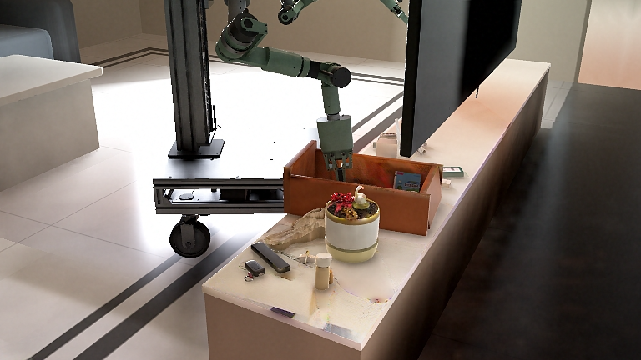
**Question:** what is the distance from camera to the spot at 203,198 minus the distance to the beige cloth at pixel 302,227
**Answer:** 0.57 m

**Question:** what is the distance from camera to the spot at 94,136 minus the distance to the small bottle at pixel 325,272
**Answer:** 1.91 m

**Question:** what is the distance from camera to the spot at 199,147 minus the distance to the spot at 364,211
**Answer:** 0.75 m

**Question:** In the actual world, the small bottle at pixel 325,272 is how far from the spot at 364,211?
**Answer:** 0.21 m

